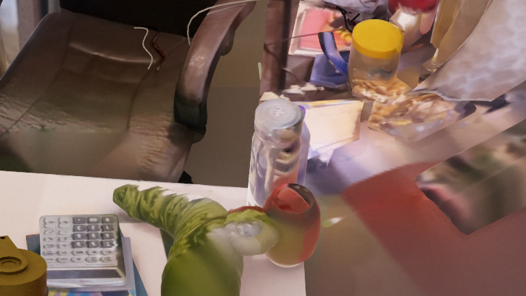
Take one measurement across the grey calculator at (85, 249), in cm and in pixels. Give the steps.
True size ≈ 13.6 cm
Edge pixels: (40, 252), (122, 248)
Apparent size = √((122 − 40)² + (252 − 248)²) = 82 px
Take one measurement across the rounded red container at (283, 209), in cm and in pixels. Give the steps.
True size ≈ 14.5 cm
Edge pixels: (290, 183), (293, 266)
Apparent size = √((293 − 290)² + (266 − 183)²) = 83 px
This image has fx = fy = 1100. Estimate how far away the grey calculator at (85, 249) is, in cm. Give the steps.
Depth = focal length × true size ÷ apparent size = 1100 × 13.6 ÷ 82 = 182.4 cm
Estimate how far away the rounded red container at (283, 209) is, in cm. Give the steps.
Depth = focal length × true size ÷ apparent size = 1100 × 14.5 ÷ 83 = 192.2 cm
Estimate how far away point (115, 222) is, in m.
1.90
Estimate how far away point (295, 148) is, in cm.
187.9
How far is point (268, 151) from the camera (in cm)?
186.8
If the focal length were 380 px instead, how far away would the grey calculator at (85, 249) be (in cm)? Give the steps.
Depth = focal length × true size ÷ apparent size = 380 × 13.6 ÷ 82 = 63.0 cm
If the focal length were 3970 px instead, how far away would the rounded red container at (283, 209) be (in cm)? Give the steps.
Depth = focal length × true size ÷ apparent size = 3970 × 14.5 ÷ 83 = 693.6 cm
